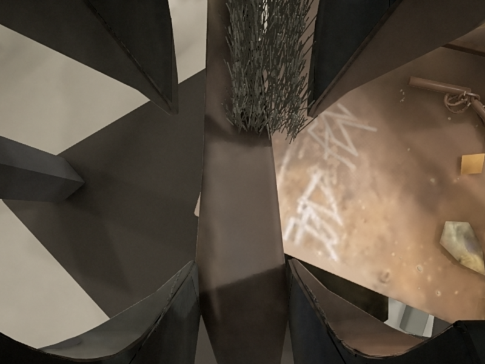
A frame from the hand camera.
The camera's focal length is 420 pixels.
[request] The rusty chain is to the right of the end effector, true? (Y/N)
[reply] Y
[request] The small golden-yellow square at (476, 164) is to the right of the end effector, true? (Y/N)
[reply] Y
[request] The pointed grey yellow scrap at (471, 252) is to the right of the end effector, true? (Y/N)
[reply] Y
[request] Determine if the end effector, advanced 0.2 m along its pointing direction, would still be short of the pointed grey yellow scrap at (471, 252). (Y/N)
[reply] N
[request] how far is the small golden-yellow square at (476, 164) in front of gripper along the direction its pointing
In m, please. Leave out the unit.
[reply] 0.135
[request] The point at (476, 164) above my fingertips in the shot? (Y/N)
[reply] Y
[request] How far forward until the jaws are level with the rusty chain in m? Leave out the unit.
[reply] 0.171
